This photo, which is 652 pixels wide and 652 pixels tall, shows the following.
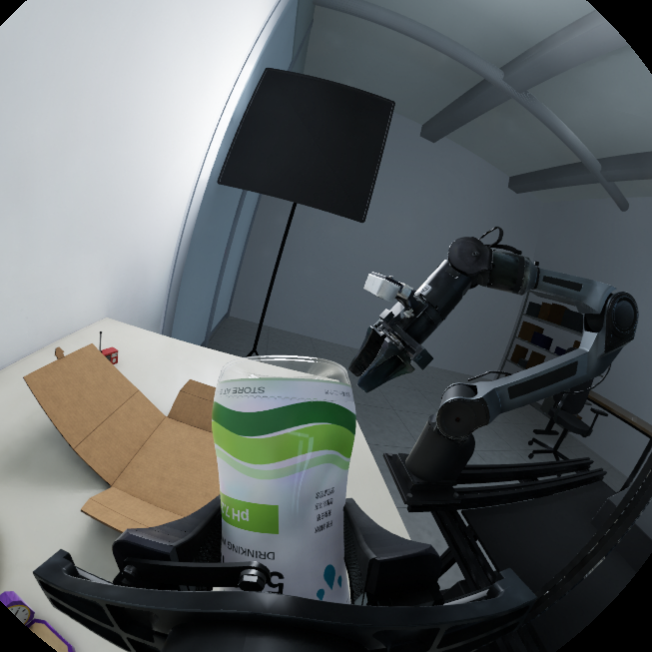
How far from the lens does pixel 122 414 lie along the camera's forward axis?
32.5 cm

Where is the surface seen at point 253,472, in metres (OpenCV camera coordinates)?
(-0.027, 0.057, 0.099)

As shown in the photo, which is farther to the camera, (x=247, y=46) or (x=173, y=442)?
(x=247, y=46)

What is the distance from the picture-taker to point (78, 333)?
0.508 m

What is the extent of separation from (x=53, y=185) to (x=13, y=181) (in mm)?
104

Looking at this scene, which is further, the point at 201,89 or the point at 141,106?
the point at 201,89

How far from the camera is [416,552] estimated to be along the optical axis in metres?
0.066

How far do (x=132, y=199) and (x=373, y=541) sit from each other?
86.8 centimetres

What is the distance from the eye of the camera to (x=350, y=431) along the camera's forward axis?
119 millimetres

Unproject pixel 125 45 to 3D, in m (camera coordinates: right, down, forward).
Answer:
(-0.389, -0.559, 0.272)

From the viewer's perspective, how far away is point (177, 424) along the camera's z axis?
0.396 meters

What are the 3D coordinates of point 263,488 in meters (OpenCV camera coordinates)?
(-0.023, 0.063, 0.097)

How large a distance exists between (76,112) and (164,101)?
14.10 inches

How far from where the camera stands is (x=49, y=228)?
0.334 m

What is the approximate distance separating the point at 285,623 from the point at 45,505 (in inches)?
12.99

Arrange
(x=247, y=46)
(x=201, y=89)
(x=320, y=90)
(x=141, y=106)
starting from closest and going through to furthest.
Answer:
(x=141, y=106), (x=201, y=89), (x=247, y=46), (x=320, y=90)

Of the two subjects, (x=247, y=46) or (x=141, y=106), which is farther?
(x=247, y=46)

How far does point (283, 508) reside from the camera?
0.313ft

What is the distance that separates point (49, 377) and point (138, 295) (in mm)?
695

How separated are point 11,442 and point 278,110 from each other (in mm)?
1661

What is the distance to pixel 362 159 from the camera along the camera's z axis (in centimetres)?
131.1

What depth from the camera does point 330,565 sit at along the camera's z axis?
0.098 m

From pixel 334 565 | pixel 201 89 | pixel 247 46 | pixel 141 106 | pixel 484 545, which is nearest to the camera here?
pixel 334 565
